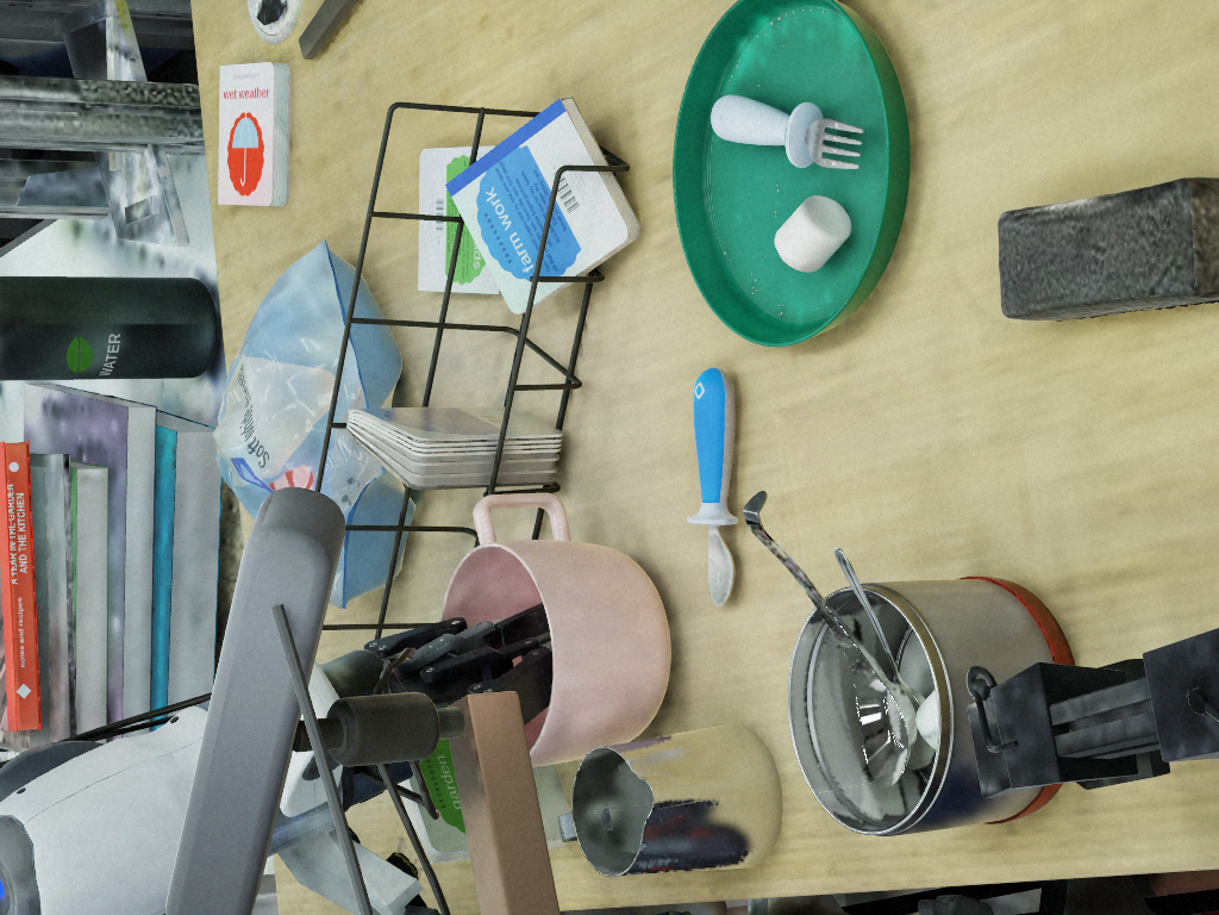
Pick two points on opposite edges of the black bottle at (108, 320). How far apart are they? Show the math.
Physical size ≈ 7.8 cm
Edges: (108, 276), (108, 378)
Apparent size = 378 - 276 = 102 px
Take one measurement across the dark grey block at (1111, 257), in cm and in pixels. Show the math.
Physical size ≈ 5.4 cm
Edges: (1104, 194), (1118, 313)
Apparent size = √((1118 - 1104)² + (313 - 194)²) = 120 px
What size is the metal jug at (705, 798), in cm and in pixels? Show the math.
Physical size ≈ 11.2 cm
Edges: (572, 807), (782, 793)
Apparent size = √((782 - 572)² + (807 - 793)²) = 210 px
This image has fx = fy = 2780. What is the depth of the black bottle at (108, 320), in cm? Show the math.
Distance = focal length · physical size / apparent size = 2780 · 7.8 / 102 = 212.6 cm
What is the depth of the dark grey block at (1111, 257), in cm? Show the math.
Distance = focal length · physical size / apparent size = 2780 · 5.4 / 120 = 125.1 cm
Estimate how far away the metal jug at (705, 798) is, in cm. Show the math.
Distance = focal length · physical size / apparent size = 2780 · 11.2 / 210 = 148.3 cm
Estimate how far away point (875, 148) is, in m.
1.378
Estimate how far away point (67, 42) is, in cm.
225.4
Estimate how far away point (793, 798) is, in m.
1.458
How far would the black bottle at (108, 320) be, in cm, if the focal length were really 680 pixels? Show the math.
Distance = focal length · physical size / apparent size = 680 · 7.8 / 102 = 52.0 cm
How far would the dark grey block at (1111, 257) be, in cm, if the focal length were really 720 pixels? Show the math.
Distance = focal length · physical size / apparent size = 720 · 5.4 / 120 = 32.4 cm
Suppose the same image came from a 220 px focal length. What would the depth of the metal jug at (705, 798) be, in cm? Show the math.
Distance = focal length · physical size / apparent size = 220 · 11.2 / 210 = 11.7 cm
